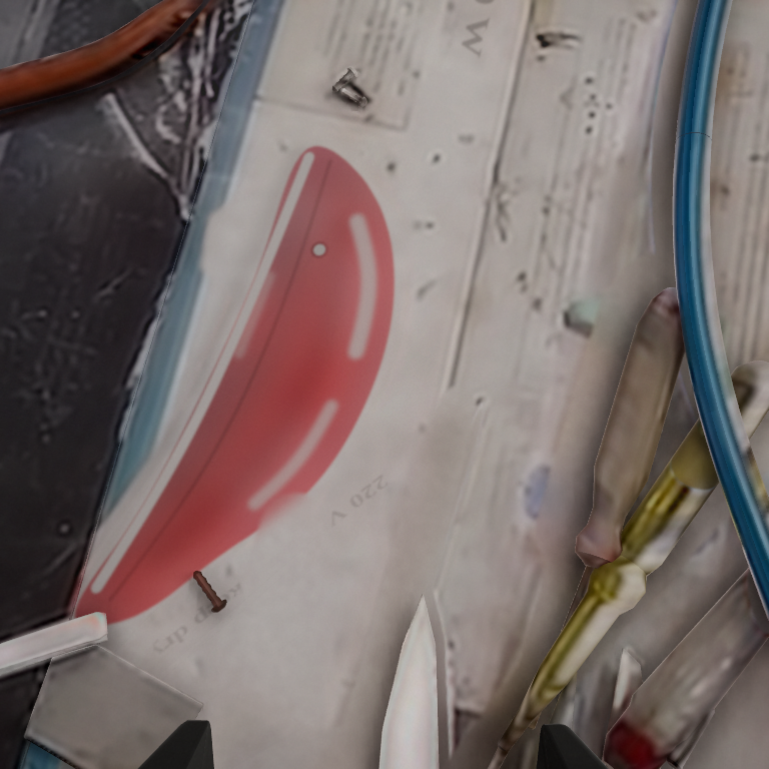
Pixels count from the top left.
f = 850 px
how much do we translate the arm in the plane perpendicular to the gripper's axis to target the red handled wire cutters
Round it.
9 cm to the left and 7 cm up
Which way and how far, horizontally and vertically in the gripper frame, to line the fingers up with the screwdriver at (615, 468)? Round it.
6 cm to the right and 3 cm down
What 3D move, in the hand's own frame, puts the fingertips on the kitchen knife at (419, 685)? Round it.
1 cm to the right, 8 cm down and 10 cm forward
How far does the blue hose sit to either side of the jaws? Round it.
9 cm to the right
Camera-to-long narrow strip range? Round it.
approx. 23 cm
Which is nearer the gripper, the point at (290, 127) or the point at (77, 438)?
the point at (77, 438)
